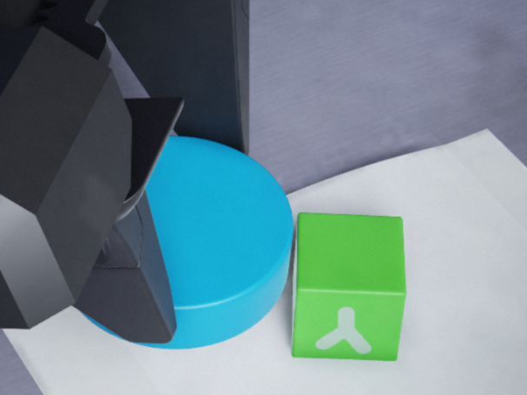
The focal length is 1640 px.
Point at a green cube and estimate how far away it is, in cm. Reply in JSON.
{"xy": [334, 287], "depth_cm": 39.7}
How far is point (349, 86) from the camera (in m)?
0.49
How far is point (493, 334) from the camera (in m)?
0.42
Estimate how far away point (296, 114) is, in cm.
48.2
